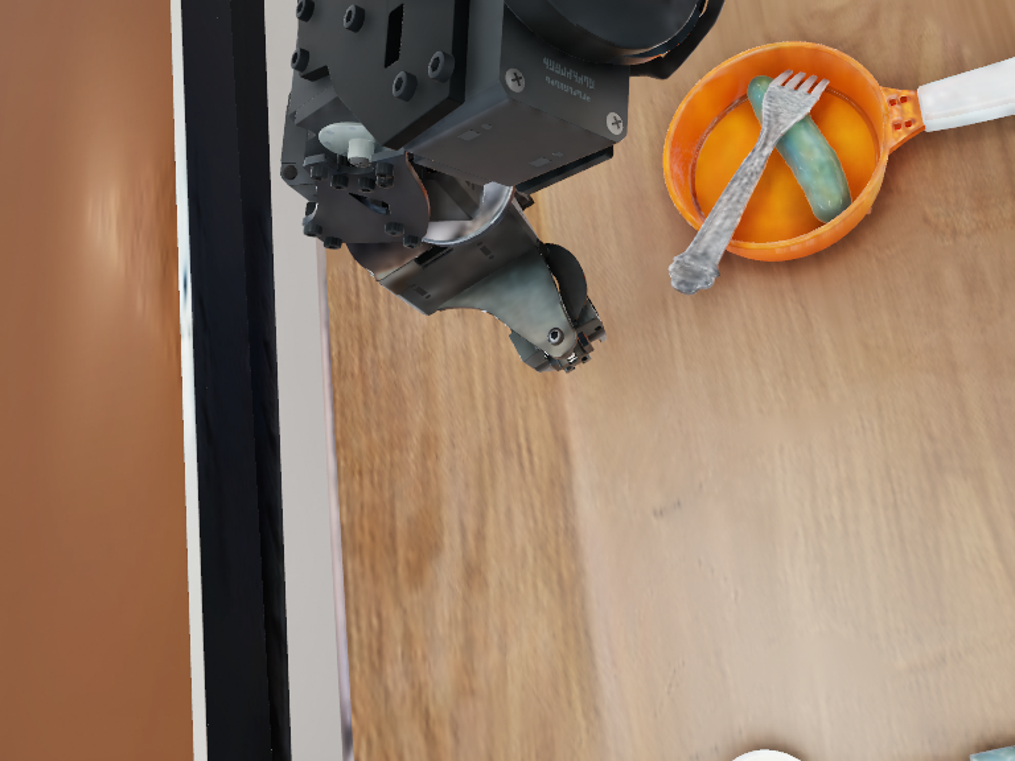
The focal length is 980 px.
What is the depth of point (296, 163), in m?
0.257
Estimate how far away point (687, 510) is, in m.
0.408
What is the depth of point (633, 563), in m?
0.413
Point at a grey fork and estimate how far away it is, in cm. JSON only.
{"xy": [706, 245], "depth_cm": 39.6}
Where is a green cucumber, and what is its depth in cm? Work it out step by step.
Location: (830, 194)
Edges: (797, 179), (837, 156)
Apparent span = √((837 − 797)² + (179 − 156)²) = 46 px
Physical span ≈ 1.8 cm
Depth = focal length × physical span / apparent span = 980 × 1.8 / 46 = 38.3 cm
